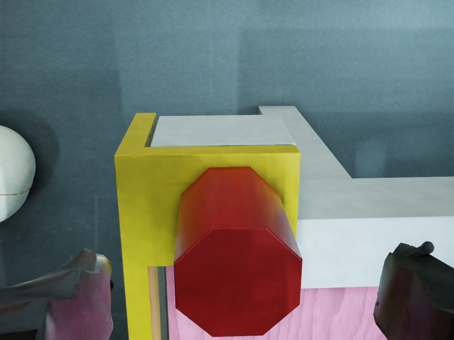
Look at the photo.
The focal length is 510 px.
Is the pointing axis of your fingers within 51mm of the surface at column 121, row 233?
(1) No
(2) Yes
2
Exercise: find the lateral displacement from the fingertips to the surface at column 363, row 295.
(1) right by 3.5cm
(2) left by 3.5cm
1
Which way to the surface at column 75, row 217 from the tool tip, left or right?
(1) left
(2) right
1
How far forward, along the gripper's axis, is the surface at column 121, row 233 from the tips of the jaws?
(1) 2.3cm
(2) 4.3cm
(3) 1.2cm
1
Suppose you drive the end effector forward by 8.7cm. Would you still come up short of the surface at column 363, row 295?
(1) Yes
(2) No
2
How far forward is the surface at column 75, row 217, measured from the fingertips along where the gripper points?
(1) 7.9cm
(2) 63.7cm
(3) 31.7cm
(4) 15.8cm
4
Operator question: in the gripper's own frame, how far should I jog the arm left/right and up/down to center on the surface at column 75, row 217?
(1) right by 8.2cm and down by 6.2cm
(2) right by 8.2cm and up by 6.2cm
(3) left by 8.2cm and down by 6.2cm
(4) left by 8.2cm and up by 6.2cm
3
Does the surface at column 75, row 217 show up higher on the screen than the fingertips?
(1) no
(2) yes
2
